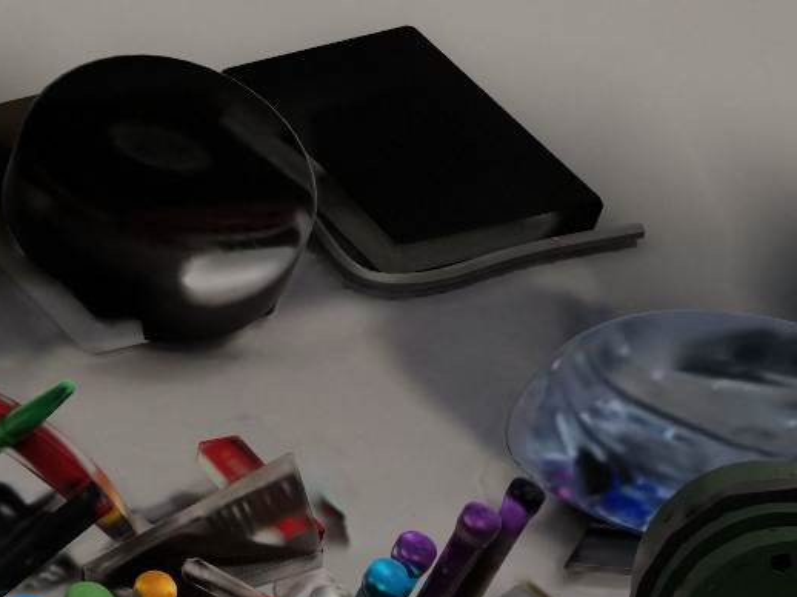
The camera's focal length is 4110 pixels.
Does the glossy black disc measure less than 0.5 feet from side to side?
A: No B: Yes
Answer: B: Yes
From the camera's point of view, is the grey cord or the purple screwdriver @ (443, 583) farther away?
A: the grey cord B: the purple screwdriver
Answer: A: the grey cord
